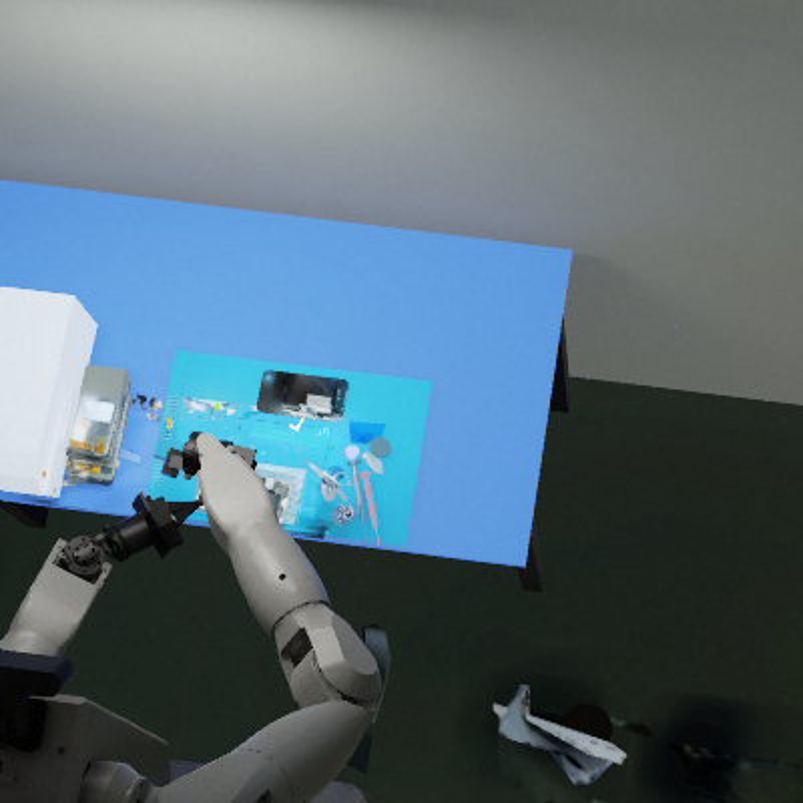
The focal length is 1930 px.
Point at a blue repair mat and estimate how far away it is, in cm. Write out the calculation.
Location: (195, 380)
Endpoints: (161, 431), (419, 463)
Apparent size = sqrt((419 - 161)^2 + (463 - 431)^2) = 260 px
True size ≈ 42.8 cm
Depth = focal length * true size / apparent size = 1930 * 42.8 / 260 = 317.7 cm
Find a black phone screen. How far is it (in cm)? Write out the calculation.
Location: (328, 398)
Endpoints: (258, 390), (347, 401)
Apparent size = sqrt((347 - 258)^2 + (401 - 390)^2) = 90 px
True size ≈ 14.7 cm
Depth = focal length * true size / apparent size = 1930 * 14.7 / 90 = 315.2 cm
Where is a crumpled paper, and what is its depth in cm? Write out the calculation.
Location: (579, 775)
Endpoints: (507, 705), (593, 782)
Apparent size = sqrt((593 - 507)^2 + (782 - 705)^2) = 115 px
True size ≈ 21.4 cm
Depth = focal length * true size / apparent size = 1930 * 21.4 / 115 = 359.1 cm
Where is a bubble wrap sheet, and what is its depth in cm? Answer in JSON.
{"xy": [284, 472], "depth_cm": 313.7}
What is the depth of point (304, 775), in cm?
245.7
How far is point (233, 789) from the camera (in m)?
2.332
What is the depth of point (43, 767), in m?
2.224
